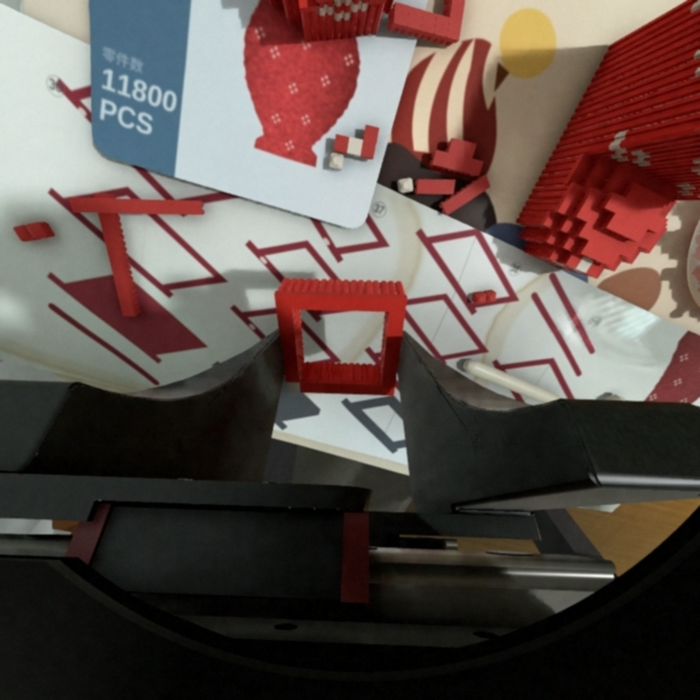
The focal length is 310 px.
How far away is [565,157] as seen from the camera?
16.5 centimetres

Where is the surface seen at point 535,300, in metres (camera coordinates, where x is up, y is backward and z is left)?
(0.034, -0.211, -0.127)

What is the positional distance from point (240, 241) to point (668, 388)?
34.5 cm

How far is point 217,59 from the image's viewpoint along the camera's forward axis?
0.15 metres

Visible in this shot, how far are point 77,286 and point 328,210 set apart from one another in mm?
162

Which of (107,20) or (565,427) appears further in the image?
(107,20)

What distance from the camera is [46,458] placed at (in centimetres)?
3.7

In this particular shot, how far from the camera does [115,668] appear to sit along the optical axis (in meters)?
0.01

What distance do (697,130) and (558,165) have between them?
69mm

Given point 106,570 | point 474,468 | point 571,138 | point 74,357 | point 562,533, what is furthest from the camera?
point 562,533

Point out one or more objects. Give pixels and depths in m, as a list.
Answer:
- short red bar (463,197): 0.177 m
- red hollow brick structure (639,102): 0.131 m
- red brick bar (112,231): 0.172 m
- red square brick ring (384,379): 0.153 m
- small red brick (43,231): 0.172 m

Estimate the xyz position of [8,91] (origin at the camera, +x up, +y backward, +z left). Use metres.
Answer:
(0.126, -0.151, 0.167)

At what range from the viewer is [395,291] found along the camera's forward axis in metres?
0.13

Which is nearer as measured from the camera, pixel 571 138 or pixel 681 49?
pixel 681 49

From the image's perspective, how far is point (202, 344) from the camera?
0.695 ft

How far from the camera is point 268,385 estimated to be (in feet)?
0.41

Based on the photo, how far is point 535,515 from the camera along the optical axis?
0.50 meters

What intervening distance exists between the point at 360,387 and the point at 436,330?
88 mm
